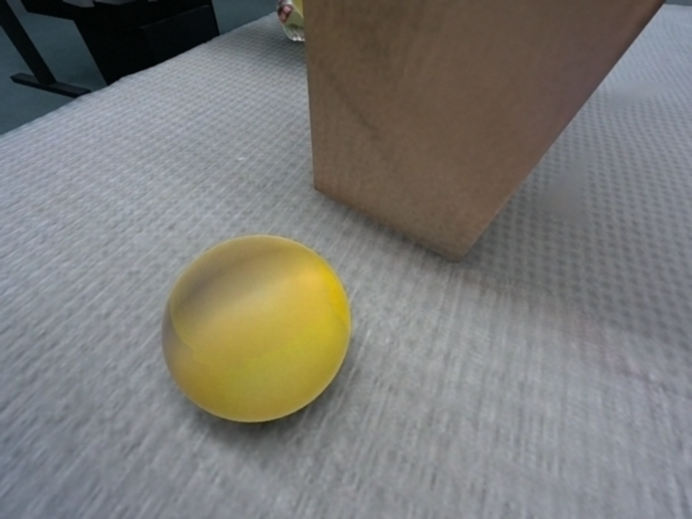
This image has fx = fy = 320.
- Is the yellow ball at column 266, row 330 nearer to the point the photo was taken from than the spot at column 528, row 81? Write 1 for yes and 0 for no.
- 1
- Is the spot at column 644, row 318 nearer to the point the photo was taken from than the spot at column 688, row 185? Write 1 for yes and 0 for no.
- 1
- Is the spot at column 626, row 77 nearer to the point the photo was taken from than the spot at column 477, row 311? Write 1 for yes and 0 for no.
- 0
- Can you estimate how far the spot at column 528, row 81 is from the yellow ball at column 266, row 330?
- 4.8 inches.
